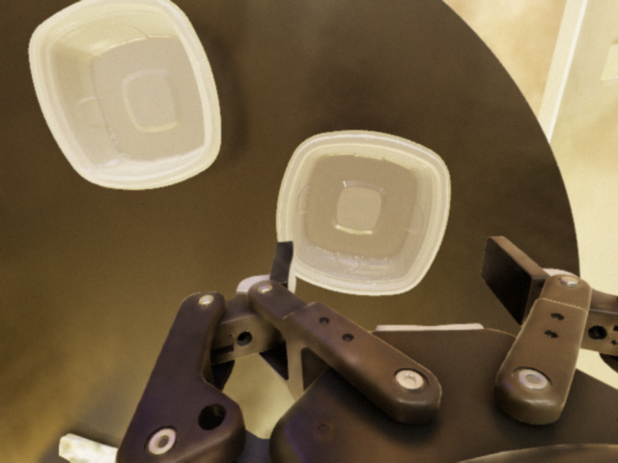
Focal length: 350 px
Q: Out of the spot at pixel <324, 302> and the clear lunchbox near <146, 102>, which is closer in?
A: The clear lunchbox near <146, 102>, by the look of it.
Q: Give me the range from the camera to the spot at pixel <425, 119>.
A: I'd estimate 376 mm.
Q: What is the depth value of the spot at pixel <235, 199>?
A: 423 mm from the camera.
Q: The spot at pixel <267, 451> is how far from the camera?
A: Looks like 74 mm.
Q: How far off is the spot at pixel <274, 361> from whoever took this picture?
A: Maybe 115 mm.
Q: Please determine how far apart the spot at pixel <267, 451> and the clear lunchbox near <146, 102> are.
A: Just about 403 mm.
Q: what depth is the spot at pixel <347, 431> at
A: 70 mm, roughly.
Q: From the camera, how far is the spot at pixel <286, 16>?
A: The camera is 357 mm from the spot at pixel <286, 16>.
